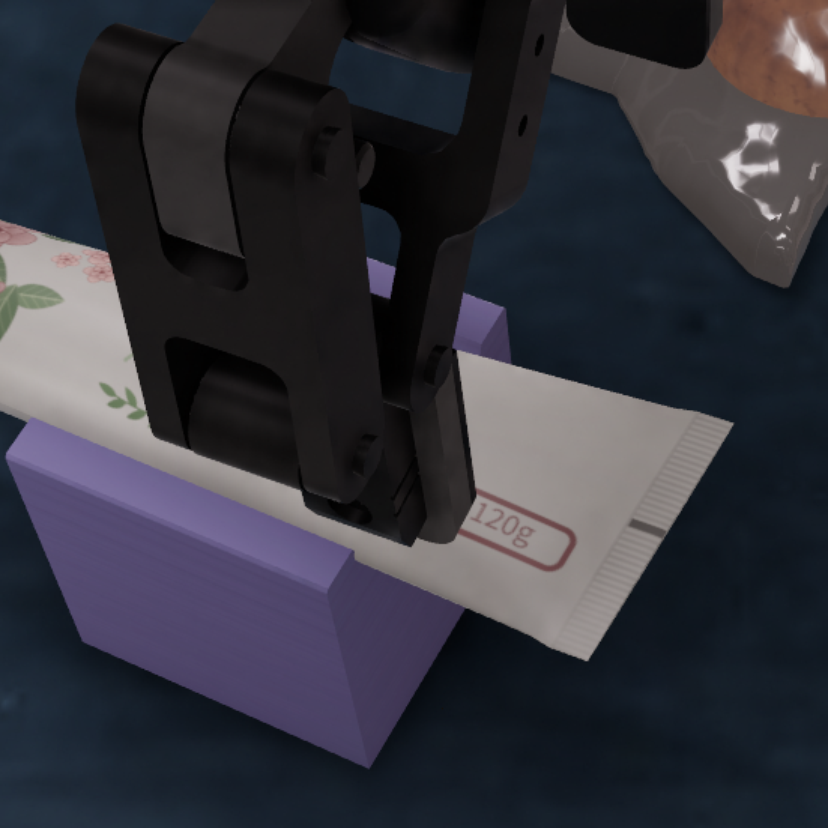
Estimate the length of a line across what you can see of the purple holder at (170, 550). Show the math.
Actual size ≈ 8.8 cm
Edges: (28, 512), (419, 685)
Size in the image = √((419 − 28)² + (685 − 512)²) = 428 px
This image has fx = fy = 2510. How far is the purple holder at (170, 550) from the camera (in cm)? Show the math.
Distance = focal length × actual size / size in the image = 2510 × 8.8 / 428 = 51.6 cm
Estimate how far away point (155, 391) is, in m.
0.280
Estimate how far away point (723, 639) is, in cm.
52.7
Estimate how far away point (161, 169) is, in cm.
24.6
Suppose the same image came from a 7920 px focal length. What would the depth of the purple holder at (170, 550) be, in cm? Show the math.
Distance = focal length × actual size / size in the image = 7920 × 8.8 / 428 = 162.8 cm
